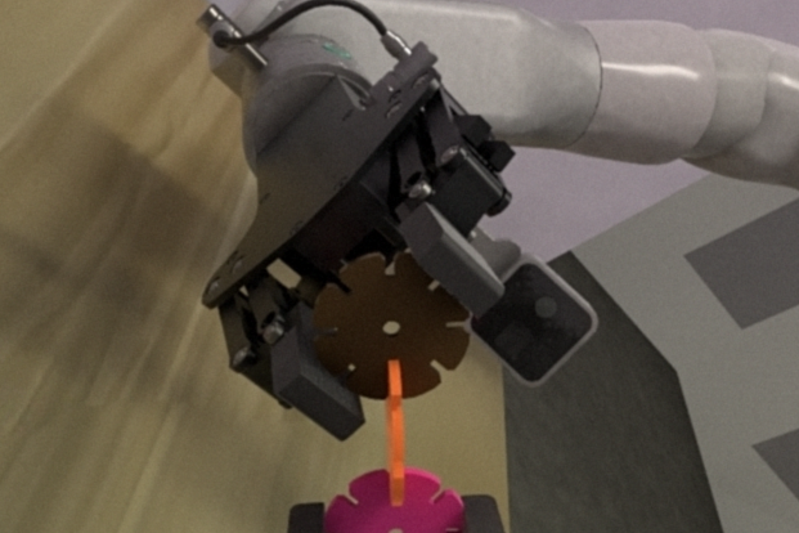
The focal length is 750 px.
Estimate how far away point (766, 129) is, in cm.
47.5
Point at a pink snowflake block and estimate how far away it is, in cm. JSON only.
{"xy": [372, 527], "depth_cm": 16.6}
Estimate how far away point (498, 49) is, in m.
0.376
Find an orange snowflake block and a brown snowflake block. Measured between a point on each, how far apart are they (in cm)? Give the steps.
Orange snowflake block: pixel (395, 474), depth: about 14.6 cm
Brown snowflake block: pixel (357, 314), depth: about 15.2 cm
Gap in the image plane: about 3.1 cm
Depth gap = 15.2 - 14.6 = 0.6 cm
Distance = sqrt(gap in the image plane^2 + depth gap^2) = sqrt(3.1^2 + 0.6^2) = 3.2 cm
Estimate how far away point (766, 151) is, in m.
0.480
